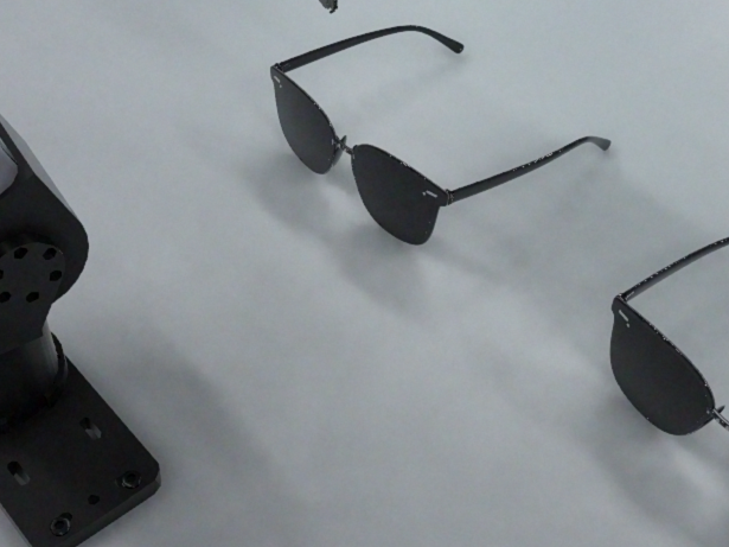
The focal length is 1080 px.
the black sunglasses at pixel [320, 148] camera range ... 63.4 centimetres
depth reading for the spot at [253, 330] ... 57.4 centimetres
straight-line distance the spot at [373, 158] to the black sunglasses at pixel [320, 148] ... 5.0 centimetres
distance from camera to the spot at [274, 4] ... 78.6 centimetres
